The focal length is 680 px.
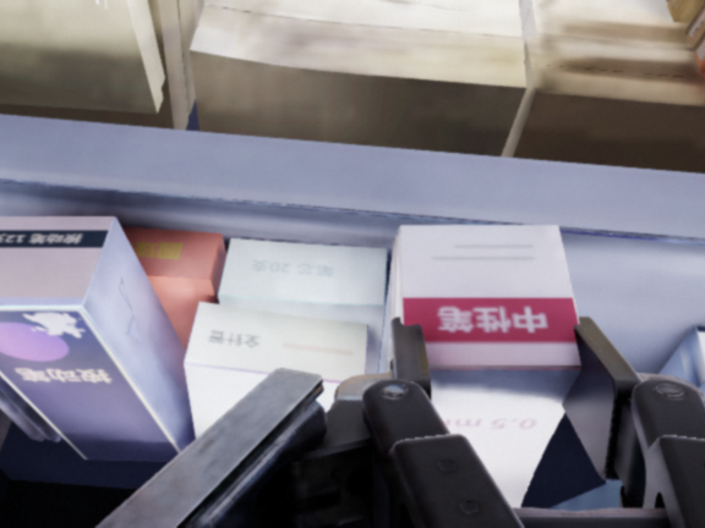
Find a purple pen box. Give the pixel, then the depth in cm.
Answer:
[100,388], 26.2 cm

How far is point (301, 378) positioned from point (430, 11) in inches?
19.71

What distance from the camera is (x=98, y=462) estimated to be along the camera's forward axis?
507mm

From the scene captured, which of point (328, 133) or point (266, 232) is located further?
point (328, 133)

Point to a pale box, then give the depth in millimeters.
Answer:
(318, 284), 270 millimeters

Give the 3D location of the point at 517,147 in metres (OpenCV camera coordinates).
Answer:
(0.137, -0.097, 0.562)

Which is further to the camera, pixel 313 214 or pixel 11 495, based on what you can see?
pixel 11 495

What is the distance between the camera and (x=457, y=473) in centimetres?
9.1

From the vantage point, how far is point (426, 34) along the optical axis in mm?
545

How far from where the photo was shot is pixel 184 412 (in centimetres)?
31.1

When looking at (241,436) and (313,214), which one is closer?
(241,436)

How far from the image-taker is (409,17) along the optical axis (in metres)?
0.55

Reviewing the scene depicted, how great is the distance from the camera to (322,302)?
0.27 metres

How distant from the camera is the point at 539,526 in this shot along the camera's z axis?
0.09 m

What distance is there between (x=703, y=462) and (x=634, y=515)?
0.039ft

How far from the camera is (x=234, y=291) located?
267 mm

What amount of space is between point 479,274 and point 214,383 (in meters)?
0.14

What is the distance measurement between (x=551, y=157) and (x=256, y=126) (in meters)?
0.25

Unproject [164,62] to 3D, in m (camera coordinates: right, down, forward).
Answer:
(-0.130, -0.139, 0.471)
